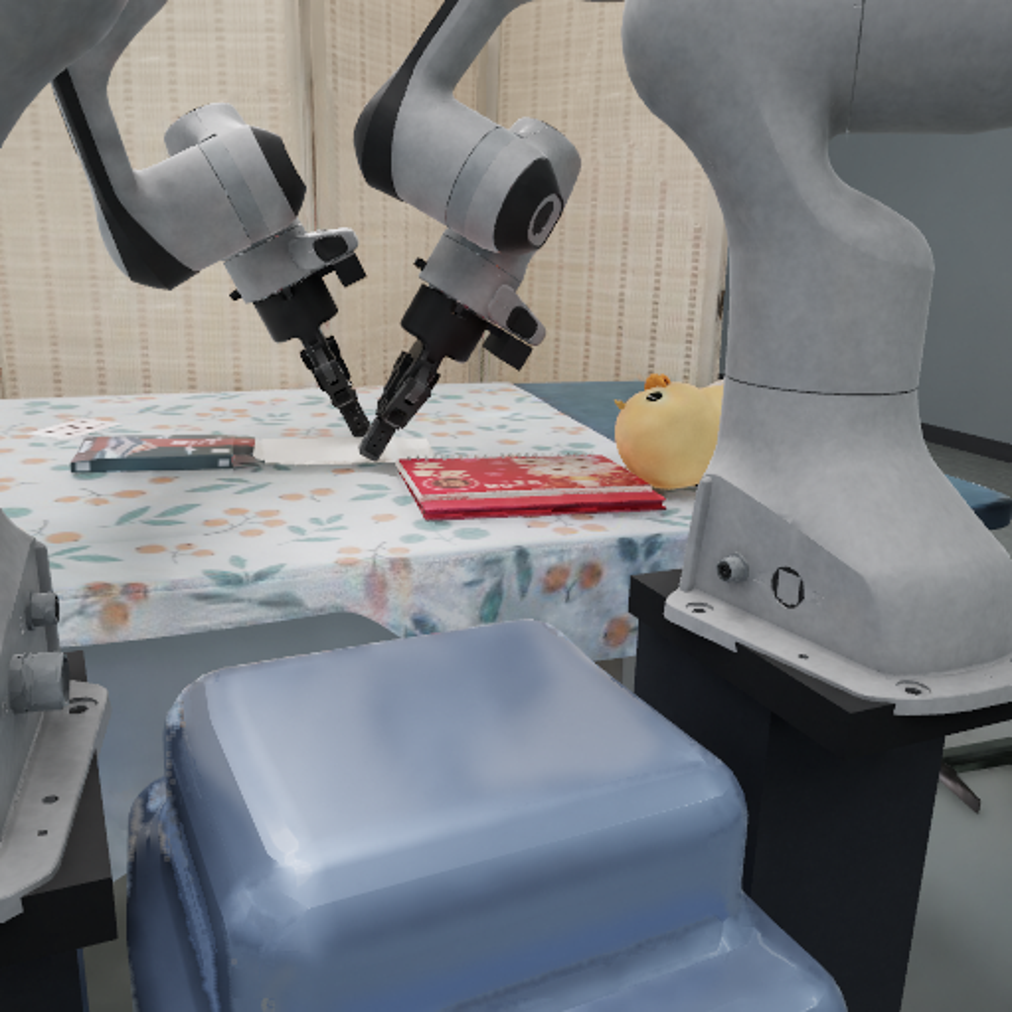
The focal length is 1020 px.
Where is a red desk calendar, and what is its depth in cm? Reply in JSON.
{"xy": [593, 475], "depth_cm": 93.9}
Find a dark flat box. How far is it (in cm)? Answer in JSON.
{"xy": [109, 457], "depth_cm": 95.7}
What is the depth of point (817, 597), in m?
0.543
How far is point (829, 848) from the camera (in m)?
0.616
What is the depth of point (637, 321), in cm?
160.0
